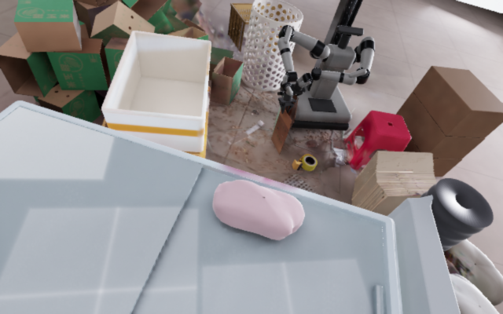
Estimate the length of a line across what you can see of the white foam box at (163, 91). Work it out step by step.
Real span ~ 42.2 cm
Endpoints: (110, 84), (206, 97)
Apparent span = sqrt((206 - 110)**2 + (97 - 84)**2) = 97 px
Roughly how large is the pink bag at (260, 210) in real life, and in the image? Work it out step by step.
Real span ~ 26.3 cm
Endpoints: (213, 195), (301, 223)
Apparent span = sqrt((301 - 213)**2 + (223 - 195)**2) = 92 px
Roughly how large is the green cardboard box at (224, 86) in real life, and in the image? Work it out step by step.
Real span ~ 37.4 cm
Endpoints: (221, 104), (229, 58)
Apparent span = sqrt((229 - 221)**2 + (104 - 58)**2) = 47 px
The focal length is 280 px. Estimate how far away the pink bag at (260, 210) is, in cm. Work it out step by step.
Distance from the camera = focal length * real span / apparent span = 280 * 26.3 / 92 = 80.0 cm
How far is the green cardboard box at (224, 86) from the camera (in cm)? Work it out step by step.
Distance from the camera = focal length * real span / apparent span = 280 * 37.4 / 47 = 222.8 cm
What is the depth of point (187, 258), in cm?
75.4
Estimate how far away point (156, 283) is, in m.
0.70
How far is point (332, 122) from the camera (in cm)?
219.7
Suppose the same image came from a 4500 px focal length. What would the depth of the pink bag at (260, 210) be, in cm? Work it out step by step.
Distance from the camera = focal length * real span / apparent span = 4500 * 26.3 / 92 = 1286.4 cm
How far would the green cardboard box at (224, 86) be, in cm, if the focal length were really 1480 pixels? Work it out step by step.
Distance from the camera = focal length * real span / apparent span = 1480 * 37.4 / 47 = 1177.7 cm
